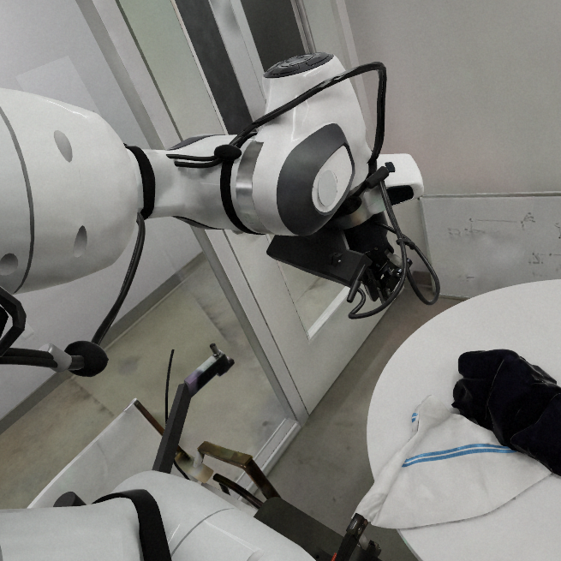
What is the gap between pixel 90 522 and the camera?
0.287 metres

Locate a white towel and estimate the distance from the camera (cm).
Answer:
[441,481], 89.8 cm

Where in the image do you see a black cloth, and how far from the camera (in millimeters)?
(546, 421), 854 millimeters

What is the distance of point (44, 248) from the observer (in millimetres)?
238

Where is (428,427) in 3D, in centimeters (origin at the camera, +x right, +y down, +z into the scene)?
(32.6, 32.3, 101.3)

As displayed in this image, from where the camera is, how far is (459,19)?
1714 millimetres

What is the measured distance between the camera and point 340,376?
223.8cm

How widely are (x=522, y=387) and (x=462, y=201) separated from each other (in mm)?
1372

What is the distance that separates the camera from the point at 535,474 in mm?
859

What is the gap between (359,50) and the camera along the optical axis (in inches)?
79.46

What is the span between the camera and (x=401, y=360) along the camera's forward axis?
1.220 m

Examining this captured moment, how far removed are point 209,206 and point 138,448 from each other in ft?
3.577

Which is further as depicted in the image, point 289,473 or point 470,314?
point 289,473

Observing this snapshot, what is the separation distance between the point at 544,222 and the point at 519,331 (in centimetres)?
99.6

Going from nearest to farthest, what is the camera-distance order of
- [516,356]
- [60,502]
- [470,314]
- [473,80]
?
1. [60,502]
2. [516,356]
3. [470,314]
4. [473,80]

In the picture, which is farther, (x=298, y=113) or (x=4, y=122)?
(x=298, y=113)

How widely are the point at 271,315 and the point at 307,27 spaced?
1088 mm

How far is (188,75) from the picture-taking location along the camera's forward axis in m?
1.434

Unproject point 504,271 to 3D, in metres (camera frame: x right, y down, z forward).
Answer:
(1.050, -0.040, 2.178)
